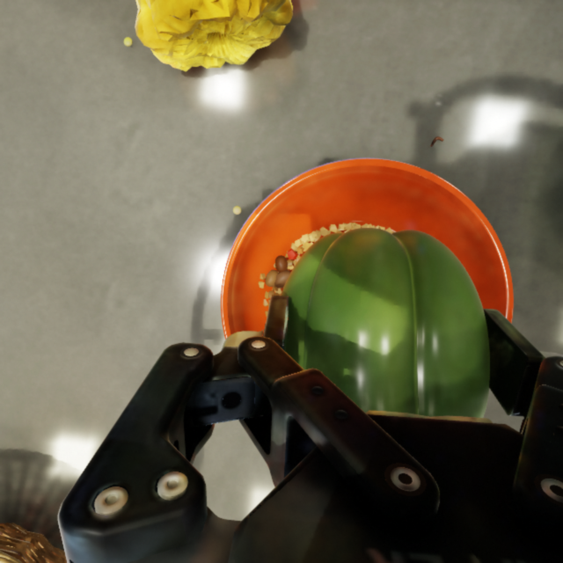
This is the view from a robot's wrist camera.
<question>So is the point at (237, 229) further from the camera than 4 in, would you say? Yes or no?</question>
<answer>yes</answer>
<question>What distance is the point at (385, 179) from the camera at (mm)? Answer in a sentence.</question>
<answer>The point at (385, 179) has a depth from the camera of 203 mm.</answer>
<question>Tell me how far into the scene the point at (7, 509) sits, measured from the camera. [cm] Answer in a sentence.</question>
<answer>The range from the camera to the point at (7, 509) is 26 cm.</answer>
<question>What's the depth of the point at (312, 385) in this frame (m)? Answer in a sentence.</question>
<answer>The point at (312, 385) lies at roughly 0.09 m from the camera.</answer>
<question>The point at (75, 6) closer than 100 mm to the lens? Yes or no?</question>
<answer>no</answer>
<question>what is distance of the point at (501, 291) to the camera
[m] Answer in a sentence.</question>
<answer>The point at (501, 291) appears at a camera distance of 0.19 m.</answer>
